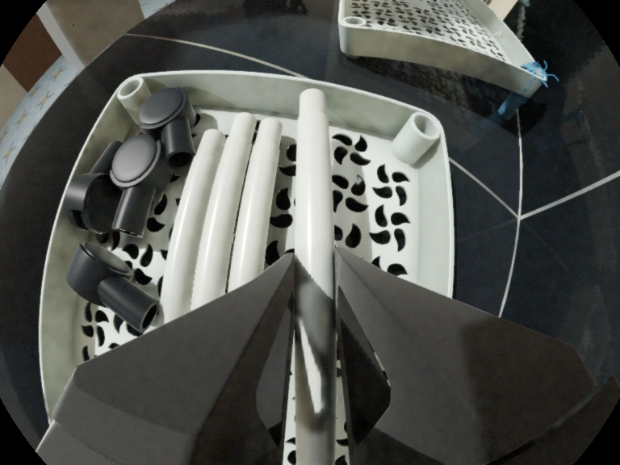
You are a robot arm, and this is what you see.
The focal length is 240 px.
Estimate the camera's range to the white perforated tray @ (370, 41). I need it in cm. It's about 14.3 cm away.
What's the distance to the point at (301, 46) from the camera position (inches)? Approximately 6.6 in.
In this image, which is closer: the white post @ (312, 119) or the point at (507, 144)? The white post @ (312, 119).
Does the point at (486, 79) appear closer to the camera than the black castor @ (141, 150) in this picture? No
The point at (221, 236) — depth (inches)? The camera is 3.9 in from the point at (221, 236).
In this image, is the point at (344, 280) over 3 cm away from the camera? Yes
